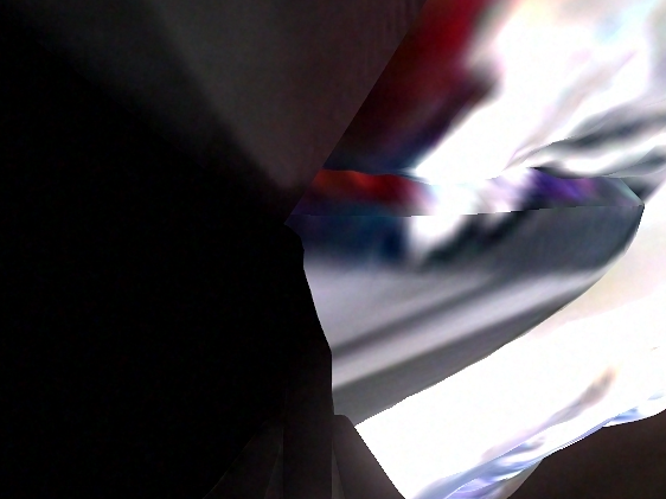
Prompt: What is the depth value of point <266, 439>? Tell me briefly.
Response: Maybe 9.6 centimetres.

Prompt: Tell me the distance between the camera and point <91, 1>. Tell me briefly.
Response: Roughly 6.2 centimetres.

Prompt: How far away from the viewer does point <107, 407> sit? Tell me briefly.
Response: About 7.9 centimetres.

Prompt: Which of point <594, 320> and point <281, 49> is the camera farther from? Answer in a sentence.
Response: That would be point <594, 320>.

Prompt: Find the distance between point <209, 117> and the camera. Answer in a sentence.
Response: I'd say 7.8 centimetres.

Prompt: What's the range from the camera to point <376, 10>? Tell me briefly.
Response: Estimated at 7.8 centimetres.

